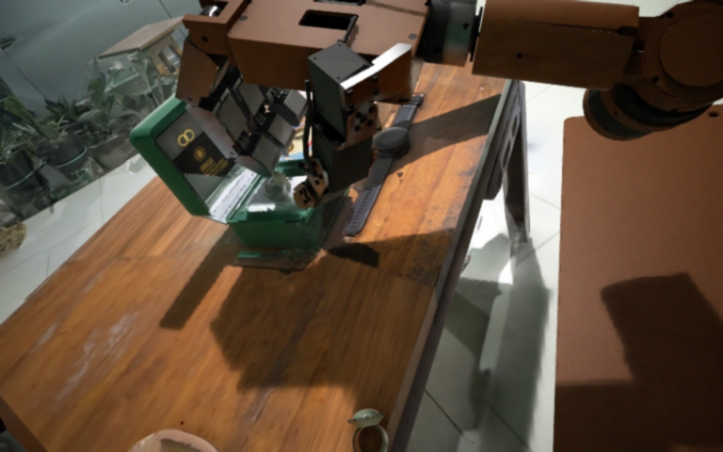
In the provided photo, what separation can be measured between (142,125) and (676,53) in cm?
39.7

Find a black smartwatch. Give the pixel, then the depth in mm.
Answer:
(385,157), 470 mm

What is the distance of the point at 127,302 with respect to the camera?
0.435m

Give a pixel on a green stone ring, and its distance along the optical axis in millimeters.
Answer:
(364,414), 248 millimeters

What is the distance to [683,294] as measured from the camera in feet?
1.181

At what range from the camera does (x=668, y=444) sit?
0.951 ft

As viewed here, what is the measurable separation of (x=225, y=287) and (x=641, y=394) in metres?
0.367

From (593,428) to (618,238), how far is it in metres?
0.198

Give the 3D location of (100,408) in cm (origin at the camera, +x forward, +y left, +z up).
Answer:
(34.6, 22.0, -15.4)

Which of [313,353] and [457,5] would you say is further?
[313,353]

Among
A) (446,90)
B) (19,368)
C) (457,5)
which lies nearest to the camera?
(457,5)

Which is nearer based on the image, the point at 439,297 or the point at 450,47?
the point at 450,47

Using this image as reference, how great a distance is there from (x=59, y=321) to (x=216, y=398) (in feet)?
0.846

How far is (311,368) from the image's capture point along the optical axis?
309mm

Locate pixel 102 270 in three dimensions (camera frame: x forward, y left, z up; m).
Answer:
(0.495, 0.313, -0.054)

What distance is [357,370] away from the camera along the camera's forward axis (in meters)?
0.296

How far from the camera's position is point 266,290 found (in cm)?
38.3

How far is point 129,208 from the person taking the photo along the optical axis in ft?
1.929

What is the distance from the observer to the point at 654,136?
19.90 inches
